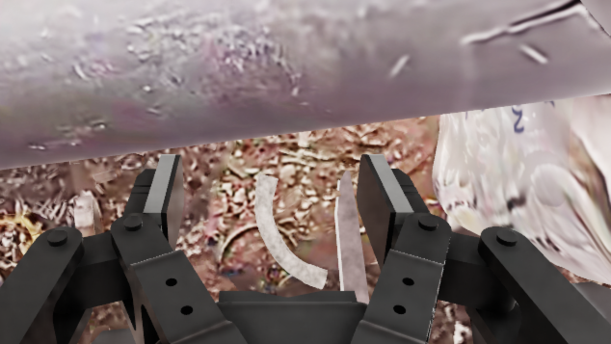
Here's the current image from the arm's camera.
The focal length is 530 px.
Question: find the forward offset of the white curved pipe bend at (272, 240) from the fingertips along the approach axis
(Unit: inches) Roughly is fine.
Answer: 13 in

Question: What's the remaining forward stroke to the knife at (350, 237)? (Unit: inches) Roughly is fine.
Answer: 13 in

Question: L/R offset to the white curved pipe bend from the tips? (Unit: inches) Roughly is fine.
Answer: Right 1 in

Question: Along the approach direction, how far must the gripper still advance to reach the point at (571, 114)? (Unit: inches) Roughly is fine.
Answer: 5 in

Question: lateral/vertical alignment correction for the knife
(Unit: inches) Roughly is fine.
Answer: Right 5 in, down 11 in

Question: How far must the end effector travel sideways and vertically to aim directly at the point at (476, 14)? (Unit: inches) Roughly is fine.
Answer: Right 3 in, up 2 in

Question: How much should the hand move up or down, in its own frame, to line up with the white curved pipe bend? (Unit: inches) Roughly is fine.
Answer: Down 11 in

Question: Where is the point at (571, 114) left-right relative to the gripper fingers, and how far? (Unit: inches) Roughly is fine.
Answer: Right 7 in

